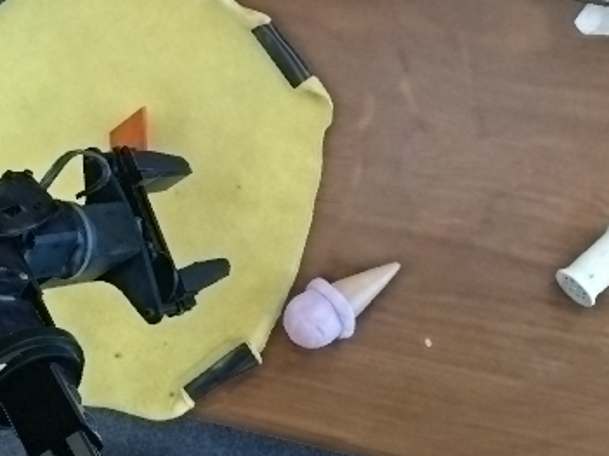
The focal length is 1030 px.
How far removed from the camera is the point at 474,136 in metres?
0.716

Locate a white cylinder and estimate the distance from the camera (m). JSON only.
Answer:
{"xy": [599, 259], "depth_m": 0.682}

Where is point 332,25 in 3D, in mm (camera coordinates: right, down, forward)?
(19, -141, 719)

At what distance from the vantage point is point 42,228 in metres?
0.472

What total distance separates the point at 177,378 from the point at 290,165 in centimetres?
16.1

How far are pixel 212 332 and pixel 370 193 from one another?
14.2 centimetres

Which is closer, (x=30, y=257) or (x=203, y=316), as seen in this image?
(x=30, y=257)

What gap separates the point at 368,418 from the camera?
675 mm

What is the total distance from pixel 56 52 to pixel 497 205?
12.49 inches

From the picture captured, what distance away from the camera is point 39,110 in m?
0.683

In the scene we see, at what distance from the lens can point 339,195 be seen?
69.8 centimetres

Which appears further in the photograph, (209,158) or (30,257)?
(209,158)

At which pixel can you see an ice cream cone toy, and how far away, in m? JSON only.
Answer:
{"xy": [313, 316], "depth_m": 0.640}

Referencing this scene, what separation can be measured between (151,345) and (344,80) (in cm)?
22.4

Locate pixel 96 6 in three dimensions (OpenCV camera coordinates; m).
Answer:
(-0.144, -0.154, 0.701)

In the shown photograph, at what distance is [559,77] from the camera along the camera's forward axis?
0.730 meters

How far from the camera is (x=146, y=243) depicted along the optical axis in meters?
0.534

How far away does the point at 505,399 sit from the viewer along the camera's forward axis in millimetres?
687
